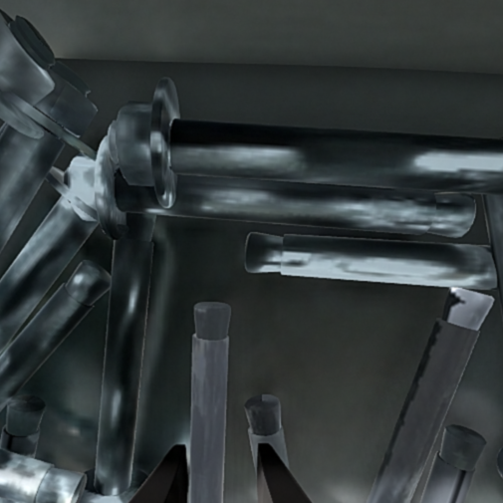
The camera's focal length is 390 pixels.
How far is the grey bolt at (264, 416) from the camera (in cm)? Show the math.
Real size: about 1.1 cm
Endpoints: (260, 394), (268, 435)
Size in the image = sqrt((268 - 260)^2 + (435 - 394)^2) = 42 px
Depth = focal length * real size / size in the image = 390 * 1.1 / 42 = 10.2 cm
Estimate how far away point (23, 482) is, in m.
0.088
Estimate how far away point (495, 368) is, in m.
0.102
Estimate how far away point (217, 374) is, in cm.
10.0
